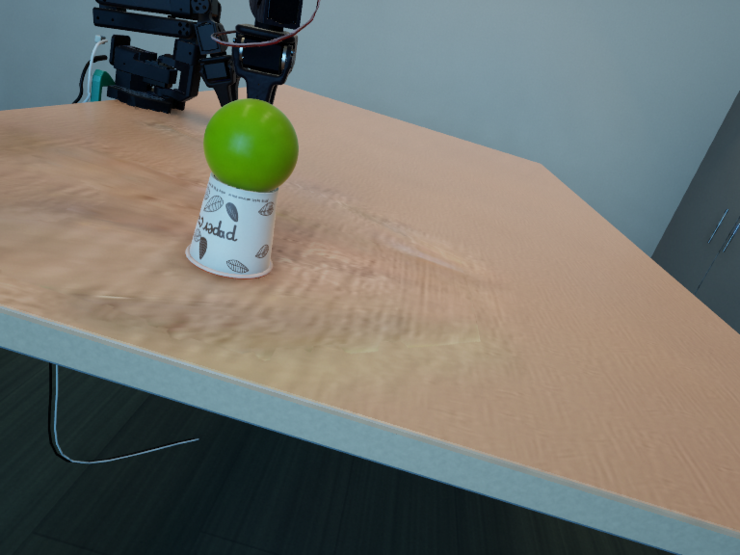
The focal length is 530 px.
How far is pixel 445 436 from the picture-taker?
0.272m

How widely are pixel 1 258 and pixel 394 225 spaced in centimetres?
37.2

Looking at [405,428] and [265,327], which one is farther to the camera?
[265,327]

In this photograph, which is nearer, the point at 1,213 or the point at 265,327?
the point at 265,327

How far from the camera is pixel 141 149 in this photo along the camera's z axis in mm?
577

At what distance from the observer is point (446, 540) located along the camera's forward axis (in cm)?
115.7

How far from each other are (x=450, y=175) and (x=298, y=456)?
0.745 metres

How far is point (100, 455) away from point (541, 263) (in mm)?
983

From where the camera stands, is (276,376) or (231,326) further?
(231,326)

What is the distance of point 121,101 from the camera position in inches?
29.87

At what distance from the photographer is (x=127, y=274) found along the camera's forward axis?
329 millimetres

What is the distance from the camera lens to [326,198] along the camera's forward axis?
0.611 metres

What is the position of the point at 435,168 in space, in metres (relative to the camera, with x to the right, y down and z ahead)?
(0.124, -0.208, 1.010)

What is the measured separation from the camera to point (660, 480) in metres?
0.290

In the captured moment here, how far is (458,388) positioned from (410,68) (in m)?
2.172

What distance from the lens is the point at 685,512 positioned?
0.271 metres

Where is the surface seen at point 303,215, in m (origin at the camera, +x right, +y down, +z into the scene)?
(-0.067, -0.062, 0.530)
